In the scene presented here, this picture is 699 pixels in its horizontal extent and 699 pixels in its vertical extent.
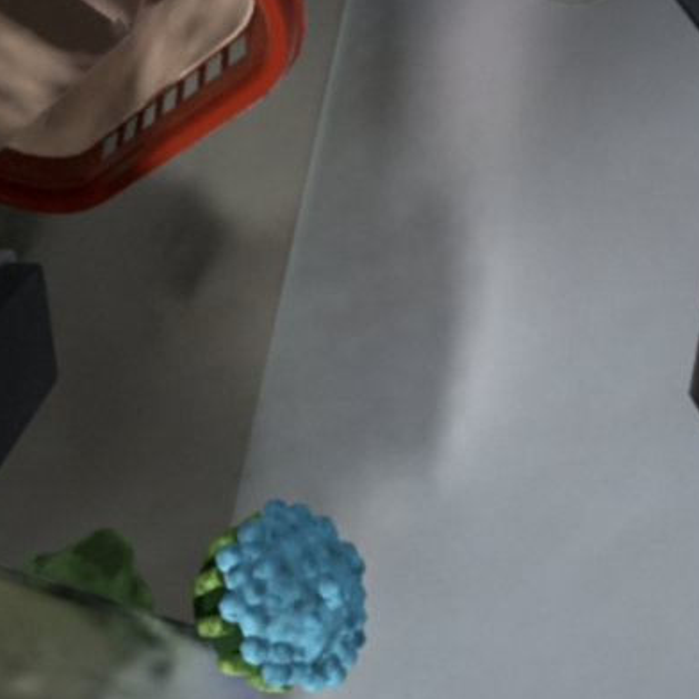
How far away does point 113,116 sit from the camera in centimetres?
27.5

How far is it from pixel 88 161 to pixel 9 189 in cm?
2.7

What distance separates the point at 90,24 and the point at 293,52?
0.164 feet

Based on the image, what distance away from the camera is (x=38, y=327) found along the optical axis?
83 mm

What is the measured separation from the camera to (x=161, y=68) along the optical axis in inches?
10.17

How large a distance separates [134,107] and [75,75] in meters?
0.06

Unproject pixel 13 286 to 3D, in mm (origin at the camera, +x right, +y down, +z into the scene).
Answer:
(-29, -5, 78)

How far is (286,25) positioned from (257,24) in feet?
0.04

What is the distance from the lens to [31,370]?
0.08 m

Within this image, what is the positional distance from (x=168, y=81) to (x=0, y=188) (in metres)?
0.08

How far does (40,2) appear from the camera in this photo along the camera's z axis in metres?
0.19

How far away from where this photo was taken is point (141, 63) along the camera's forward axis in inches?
10.61

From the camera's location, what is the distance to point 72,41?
0.654ft

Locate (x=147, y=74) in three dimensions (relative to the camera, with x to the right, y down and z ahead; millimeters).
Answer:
(-58, -79, 265)

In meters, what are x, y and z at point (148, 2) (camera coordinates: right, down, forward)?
(-0.053, -0.091, 0.241)

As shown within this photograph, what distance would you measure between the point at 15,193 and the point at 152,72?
2.60 inches

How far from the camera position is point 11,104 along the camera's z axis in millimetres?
222

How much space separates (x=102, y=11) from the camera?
0.628 ft
